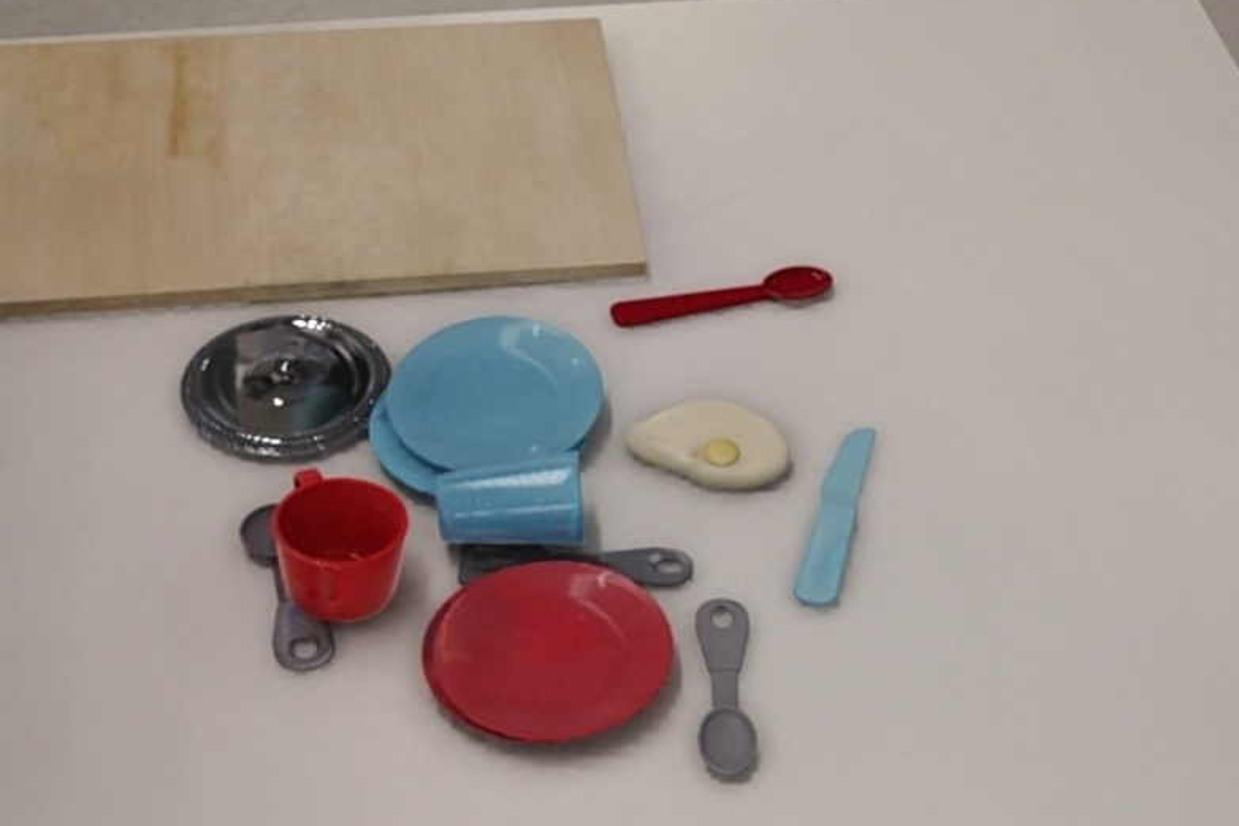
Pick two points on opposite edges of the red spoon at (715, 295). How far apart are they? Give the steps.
True span ≈ 11.4 cm
Endpoints: (610, 312), (832, 277)
Span in pixels = √((832 − 610)² + (312 − 277)²) = 225 px
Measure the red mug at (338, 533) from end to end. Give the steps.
True span ≈ 6.2 cm
Endpoints: (318, 618), (352, 479)
Span in pixels = √((352 − 318)² + (618 − 479)²) = 143 px
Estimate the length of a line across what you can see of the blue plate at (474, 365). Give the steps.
True span ≈ 9.9 cm
Endpoints: (386, 407), (600, 372)
Span in pixels = √((600 − 386)² + (407 − 372)²) = 217 px
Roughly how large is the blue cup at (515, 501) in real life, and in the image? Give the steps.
True span ≈ 6.2 cm
Endpoints: (437, 507), (581, 497)
Span in pixels = √((581 − 437)² + (507 − 497)²) = 144 px
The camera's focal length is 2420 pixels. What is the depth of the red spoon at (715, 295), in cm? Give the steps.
Depth = focal length × true span ÷ span in pixels = 2420 × 11.4 ÷ 225 = 122.6 cm
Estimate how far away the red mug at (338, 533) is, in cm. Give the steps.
Depth = focal length × true span ÷ span in pixels = 2420 × 6.2 ÷ 143 = 104.9 cm
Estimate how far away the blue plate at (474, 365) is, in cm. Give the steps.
Depth = focal length × true span ÷ span in pixels = 2420 × 9.9 ÷ 217 = 110.4 cm
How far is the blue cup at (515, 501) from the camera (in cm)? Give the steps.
Depth = focal length × true span ÷ span in pixels = 2420 × 6.2 ÷ 144 = 104.2 cm
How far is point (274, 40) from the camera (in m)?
1.31
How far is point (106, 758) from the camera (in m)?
0.96
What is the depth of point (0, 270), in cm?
116.0
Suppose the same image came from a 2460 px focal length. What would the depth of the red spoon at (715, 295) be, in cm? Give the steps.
Depth = focal length × true span ÷ span in pixels = 2460 × 11.4 ÷ 225 = 124.6 cm
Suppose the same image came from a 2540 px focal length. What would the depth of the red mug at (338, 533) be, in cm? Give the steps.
Depth = focal length × true span ÷ span in pixels = 2540 × 6.2 ÷ 143 = 110.1 cm
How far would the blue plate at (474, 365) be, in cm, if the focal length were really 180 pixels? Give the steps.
Depth = focal length × true span ÷ span in pixels = 180 × 9.9 ÷ 217 = 8.2 cm
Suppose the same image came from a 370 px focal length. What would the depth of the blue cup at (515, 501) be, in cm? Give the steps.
Depth = focal length × true span ÷ span in pixels = 370 × 6.2 ÷ 144 = 15.9 cm
